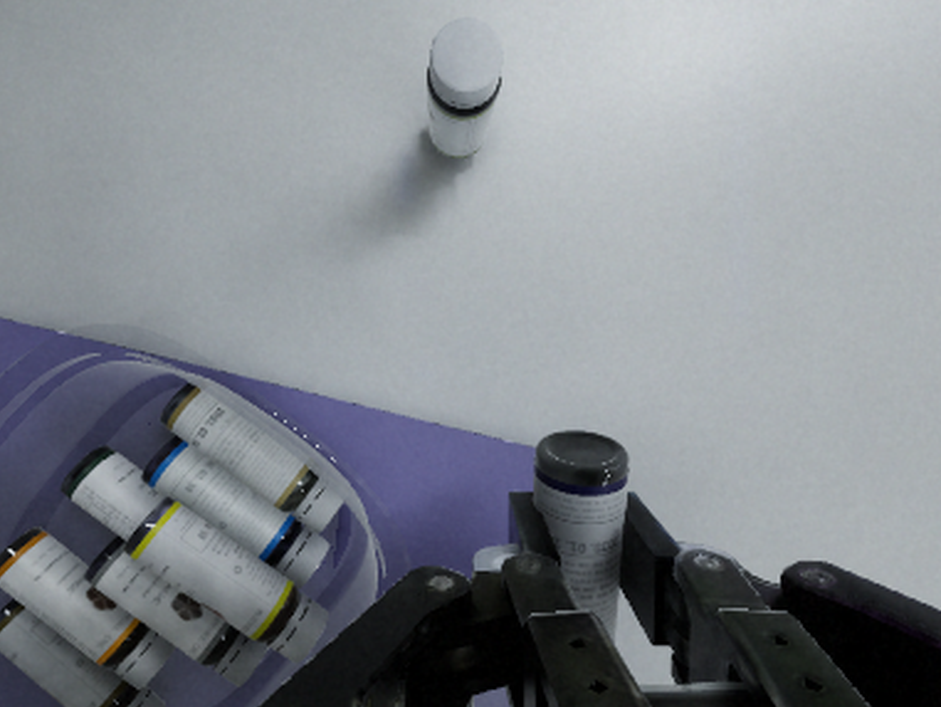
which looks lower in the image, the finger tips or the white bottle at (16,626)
The white bottle at (16,626).

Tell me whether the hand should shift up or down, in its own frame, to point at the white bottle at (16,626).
Down.

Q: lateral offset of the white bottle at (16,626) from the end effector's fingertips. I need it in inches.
Left by 8.2 in.

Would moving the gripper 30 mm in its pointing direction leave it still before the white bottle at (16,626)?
Yes.

